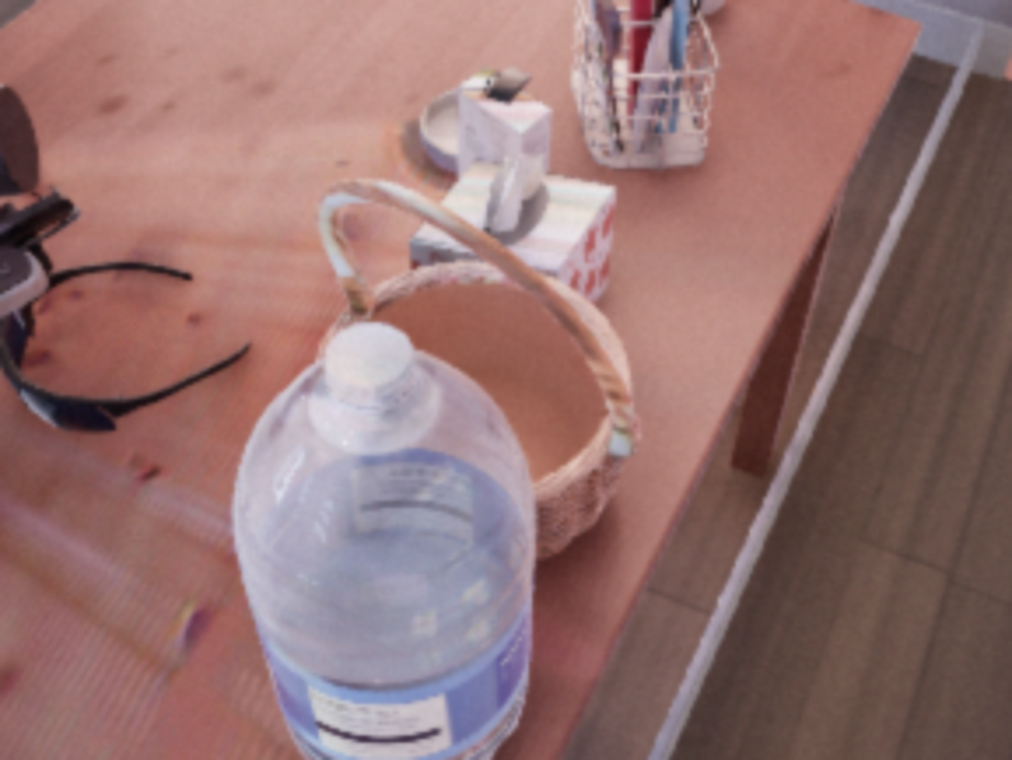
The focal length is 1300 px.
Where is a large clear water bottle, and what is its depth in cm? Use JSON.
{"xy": [393, 593], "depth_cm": 58.9}
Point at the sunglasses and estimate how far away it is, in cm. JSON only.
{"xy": [43, 404], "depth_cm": 89.5}
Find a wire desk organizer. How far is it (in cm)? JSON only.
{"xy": [684, 152], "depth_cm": 114.5}
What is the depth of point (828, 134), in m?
1.20
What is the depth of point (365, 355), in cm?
56.2
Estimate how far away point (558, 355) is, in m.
0.95
